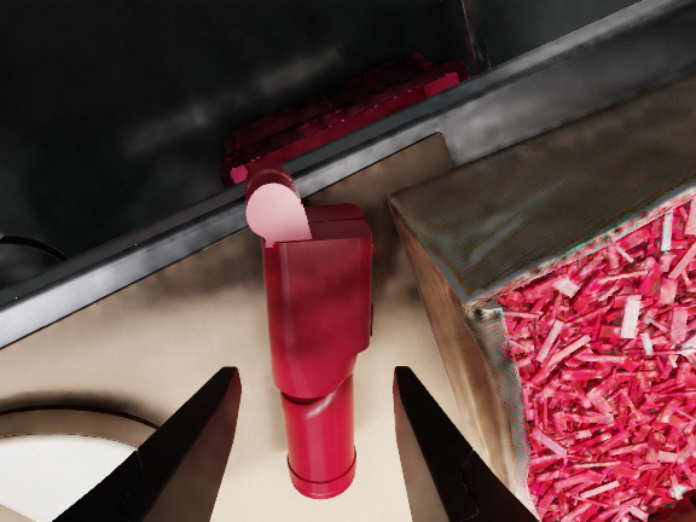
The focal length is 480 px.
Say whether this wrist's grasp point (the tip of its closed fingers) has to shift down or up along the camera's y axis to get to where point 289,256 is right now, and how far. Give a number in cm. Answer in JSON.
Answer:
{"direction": "up", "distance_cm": 3.3}

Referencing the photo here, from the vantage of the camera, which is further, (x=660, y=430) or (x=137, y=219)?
(x=137, y=219)

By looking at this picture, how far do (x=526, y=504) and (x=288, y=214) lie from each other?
11.1cm

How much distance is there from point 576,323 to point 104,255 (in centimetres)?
17.3

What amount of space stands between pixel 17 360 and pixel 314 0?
82.8 cm

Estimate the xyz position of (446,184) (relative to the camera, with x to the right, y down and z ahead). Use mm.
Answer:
(30, -24, 149)

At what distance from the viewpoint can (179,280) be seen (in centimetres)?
15.7

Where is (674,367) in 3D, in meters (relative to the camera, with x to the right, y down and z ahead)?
(0.142, 0.047, 0.210)

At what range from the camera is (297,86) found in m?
0.890

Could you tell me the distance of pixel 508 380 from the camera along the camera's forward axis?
0.386 feet

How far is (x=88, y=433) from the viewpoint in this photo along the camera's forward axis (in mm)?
162

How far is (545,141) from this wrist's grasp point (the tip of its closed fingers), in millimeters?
99

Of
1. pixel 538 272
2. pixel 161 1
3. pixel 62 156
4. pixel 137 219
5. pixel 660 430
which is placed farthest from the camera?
pixel 137 219

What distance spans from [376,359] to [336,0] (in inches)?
32.06

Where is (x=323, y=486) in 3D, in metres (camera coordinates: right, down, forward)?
(-0.009, 0.082, 0.176)

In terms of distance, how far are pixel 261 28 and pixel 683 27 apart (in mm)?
797

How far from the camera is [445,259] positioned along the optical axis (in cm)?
11.8

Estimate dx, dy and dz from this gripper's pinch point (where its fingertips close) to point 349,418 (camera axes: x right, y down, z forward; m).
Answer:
(0.009, 0.024, 0.036)

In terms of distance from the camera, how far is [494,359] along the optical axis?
0.113 m

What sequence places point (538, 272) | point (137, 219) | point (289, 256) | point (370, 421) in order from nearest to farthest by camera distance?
point (538, 272)
point (289, 256)
point (370, 421)
point (137, 219)

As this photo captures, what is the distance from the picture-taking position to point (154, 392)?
6.89 inches

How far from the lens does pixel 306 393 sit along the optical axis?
15.5cm

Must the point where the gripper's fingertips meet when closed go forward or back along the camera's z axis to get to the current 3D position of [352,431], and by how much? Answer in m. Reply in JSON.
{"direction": "forward", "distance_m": 0.041}

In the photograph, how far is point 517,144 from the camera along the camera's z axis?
0.157 meters

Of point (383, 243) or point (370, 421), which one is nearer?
point (383, 243)
